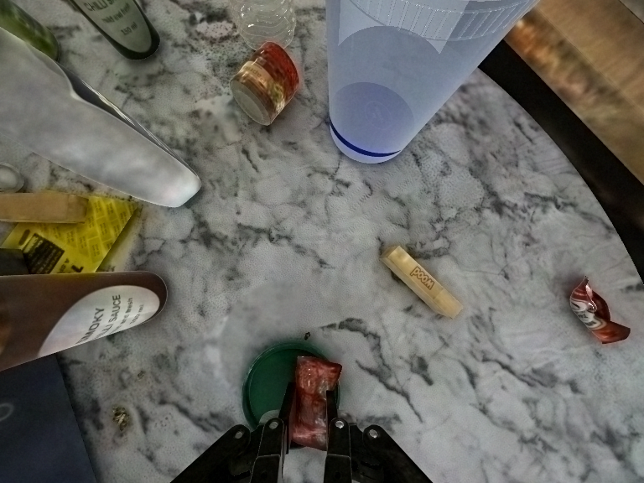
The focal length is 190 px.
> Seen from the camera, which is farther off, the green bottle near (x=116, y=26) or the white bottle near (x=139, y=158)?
the green bottle
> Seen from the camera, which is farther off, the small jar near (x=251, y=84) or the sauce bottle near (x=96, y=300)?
the small jar
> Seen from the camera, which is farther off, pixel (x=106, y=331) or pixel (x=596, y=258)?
pixel (x=596, y=258)
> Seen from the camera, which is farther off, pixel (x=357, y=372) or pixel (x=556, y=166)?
pixel (x=556, y=166)
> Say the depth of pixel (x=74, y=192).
19.1 cm
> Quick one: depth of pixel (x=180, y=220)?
18.9 cm
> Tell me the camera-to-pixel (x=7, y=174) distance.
18.1 cm
